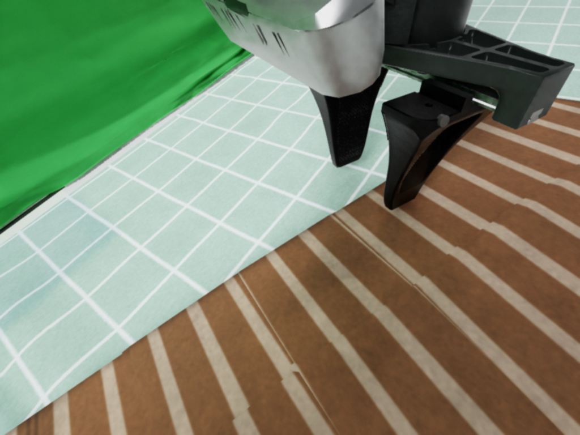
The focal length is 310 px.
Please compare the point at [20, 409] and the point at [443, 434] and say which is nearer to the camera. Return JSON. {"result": "point at [443, 434]"}
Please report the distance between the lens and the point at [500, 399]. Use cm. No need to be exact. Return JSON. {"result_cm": 12}
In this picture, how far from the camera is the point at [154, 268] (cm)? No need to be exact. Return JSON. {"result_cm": 21}
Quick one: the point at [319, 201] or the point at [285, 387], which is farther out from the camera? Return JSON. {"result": "point at [319, 201]"}
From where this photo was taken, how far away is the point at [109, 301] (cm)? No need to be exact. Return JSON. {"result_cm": 20}
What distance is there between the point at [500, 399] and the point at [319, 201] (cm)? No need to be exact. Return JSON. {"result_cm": 15}
